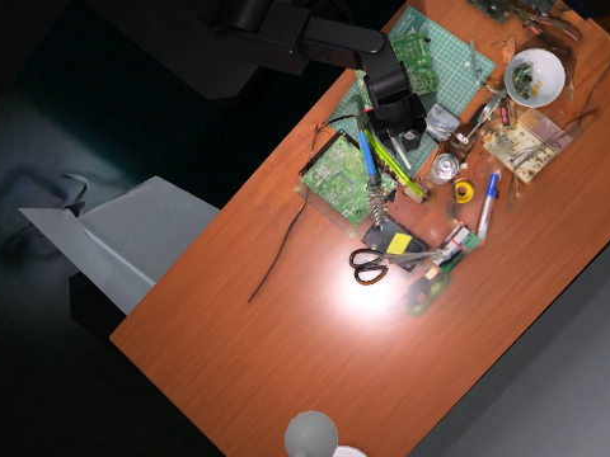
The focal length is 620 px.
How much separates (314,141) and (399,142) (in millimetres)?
176

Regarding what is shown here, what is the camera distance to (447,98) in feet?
4.119

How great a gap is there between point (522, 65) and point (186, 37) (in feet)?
3.439

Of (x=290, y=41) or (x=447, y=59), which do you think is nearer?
(x=290, y=41)

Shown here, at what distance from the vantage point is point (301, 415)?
1.903 feet

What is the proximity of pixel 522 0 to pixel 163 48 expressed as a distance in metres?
1.077

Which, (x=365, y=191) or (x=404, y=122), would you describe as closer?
(x=404, y=122)

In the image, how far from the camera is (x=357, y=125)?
120.0 cm

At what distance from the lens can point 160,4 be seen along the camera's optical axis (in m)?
1.176

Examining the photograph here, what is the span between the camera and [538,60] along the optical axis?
121.3 centimetres

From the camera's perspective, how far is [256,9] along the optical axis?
3.780 feet

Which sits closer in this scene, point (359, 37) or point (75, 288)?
point (359, 37)

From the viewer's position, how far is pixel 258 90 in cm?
197.2

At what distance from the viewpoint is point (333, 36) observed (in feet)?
3.618

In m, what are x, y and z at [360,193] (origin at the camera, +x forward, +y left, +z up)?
(1.257, -0.112, 0.071)

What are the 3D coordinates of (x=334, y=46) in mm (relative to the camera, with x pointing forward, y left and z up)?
(1107, -53, 326)

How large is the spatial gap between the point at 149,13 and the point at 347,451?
1.377m
